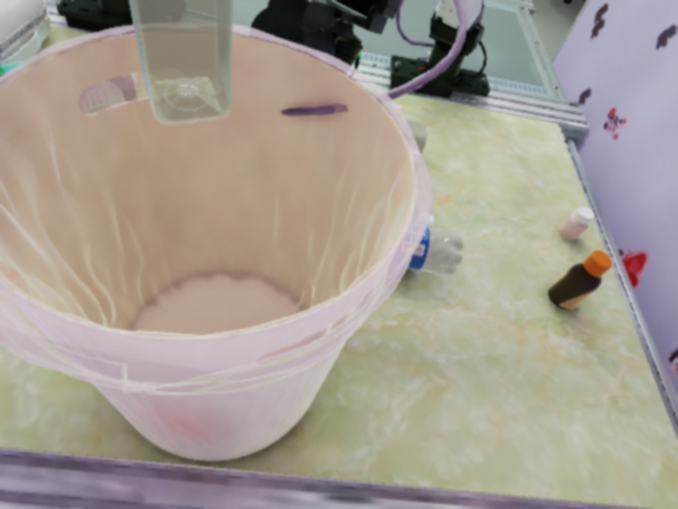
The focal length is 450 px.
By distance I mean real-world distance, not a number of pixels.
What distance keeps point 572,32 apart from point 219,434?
45.30 inches

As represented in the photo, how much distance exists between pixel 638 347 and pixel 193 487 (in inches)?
22.75

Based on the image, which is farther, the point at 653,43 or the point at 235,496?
the point at 653,43

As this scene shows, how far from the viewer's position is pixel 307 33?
37.6 cm

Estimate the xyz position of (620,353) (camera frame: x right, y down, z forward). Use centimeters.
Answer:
(37.2, 13.0, 59.5)

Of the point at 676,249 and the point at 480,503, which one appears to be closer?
the point at 480,503

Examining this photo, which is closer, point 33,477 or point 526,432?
point 33,477

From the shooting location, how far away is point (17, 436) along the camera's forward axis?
0.420 metres

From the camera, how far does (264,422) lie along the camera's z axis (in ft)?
1.149

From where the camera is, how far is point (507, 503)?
479 mm

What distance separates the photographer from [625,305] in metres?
0.646

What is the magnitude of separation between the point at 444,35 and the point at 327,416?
0.666 m

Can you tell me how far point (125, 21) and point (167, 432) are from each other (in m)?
0.766

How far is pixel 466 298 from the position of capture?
23.82 inches

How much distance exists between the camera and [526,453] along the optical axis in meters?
0.493

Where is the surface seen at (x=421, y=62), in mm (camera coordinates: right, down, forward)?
(166, -384, 903)

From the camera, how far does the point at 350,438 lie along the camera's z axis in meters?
0.471
